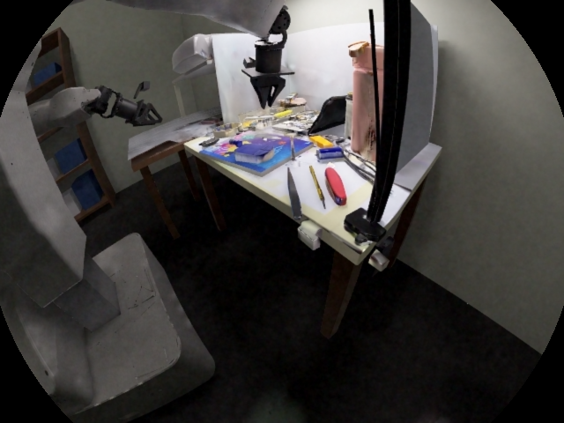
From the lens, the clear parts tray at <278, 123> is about 18.5 inches away.
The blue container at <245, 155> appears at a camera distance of 13.0 inches.
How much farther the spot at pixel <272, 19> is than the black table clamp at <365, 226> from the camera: 1.8 inches.
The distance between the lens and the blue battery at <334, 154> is 13.0 inches.
